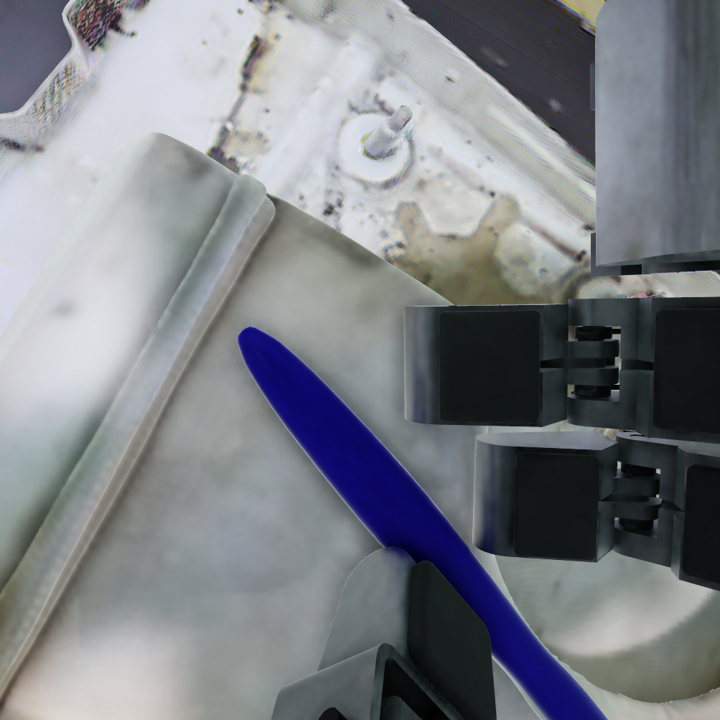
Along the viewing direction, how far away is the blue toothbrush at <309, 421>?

11.4 centimeters

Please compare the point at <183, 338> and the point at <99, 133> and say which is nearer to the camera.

The point at <183, 338>

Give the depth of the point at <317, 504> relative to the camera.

13.9 centimeters

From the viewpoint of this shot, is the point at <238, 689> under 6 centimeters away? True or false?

False

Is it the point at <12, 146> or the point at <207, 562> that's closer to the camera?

The point at <207, 562>

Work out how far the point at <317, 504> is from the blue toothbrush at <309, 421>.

3.3 centimeters

